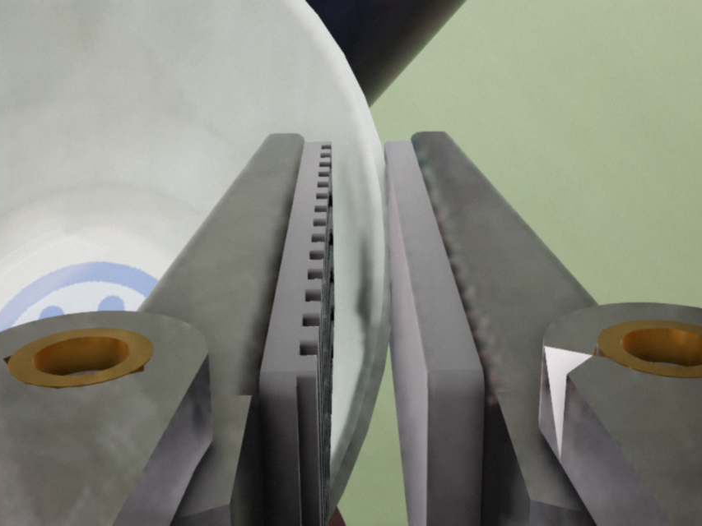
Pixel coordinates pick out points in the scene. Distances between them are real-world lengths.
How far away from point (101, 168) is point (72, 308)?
0.076 ft

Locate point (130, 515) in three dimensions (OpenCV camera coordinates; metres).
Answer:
(-0.007, 0.008, 0.031)

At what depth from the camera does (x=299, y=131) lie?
12.6 centimetres

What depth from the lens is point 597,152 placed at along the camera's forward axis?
64.56 inches

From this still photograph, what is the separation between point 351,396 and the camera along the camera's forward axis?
0.313 feet

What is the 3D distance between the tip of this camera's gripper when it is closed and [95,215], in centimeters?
6.5

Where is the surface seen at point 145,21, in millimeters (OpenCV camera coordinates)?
(-29, -34, 138)

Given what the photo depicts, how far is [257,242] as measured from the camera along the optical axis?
0.071 meters

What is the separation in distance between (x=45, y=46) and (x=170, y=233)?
34 millimetres

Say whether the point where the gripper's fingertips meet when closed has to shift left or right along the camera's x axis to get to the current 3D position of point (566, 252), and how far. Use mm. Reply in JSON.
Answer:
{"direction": "right", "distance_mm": 333}

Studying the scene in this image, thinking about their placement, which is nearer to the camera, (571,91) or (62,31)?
(62,31)

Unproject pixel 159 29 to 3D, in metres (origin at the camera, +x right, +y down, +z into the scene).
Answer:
(-0.027, -0.033, 0.137)

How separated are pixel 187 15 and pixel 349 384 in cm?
6.0

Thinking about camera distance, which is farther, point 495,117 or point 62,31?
point 495,117

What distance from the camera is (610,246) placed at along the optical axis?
1.549 metres

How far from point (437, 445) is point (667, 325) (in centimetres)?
1.5

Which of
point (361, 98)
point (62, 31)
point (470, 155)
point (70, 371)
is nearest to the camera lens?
point (70, 371)

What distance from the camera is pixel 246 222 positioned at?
7.6cm

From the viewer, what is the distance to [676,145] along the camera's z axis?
5.785 feet

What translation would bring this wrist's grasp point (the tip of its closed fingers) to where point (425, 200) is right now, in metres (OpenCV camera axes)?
(0.006, -0.002, -0.027)

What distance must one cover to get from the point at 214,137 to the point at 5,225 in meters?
0.042

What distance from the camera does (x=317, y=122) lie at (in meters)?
0.119

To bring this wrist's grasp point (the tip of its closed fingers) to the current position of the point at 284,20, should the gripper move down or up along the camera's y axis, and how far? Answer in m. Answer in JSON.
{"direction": "up", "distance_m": 0.025}

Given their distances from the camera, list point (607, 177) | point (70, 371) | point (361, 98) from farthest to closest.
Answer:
point (607, 177)
point (361, 98)
point (70, 371)

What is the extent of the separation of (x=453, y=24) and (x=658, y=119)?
1.485 feet

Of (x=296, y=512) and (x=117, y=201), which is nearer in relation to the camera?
(x=296, y=512)

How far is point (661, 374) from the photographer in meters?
0.038
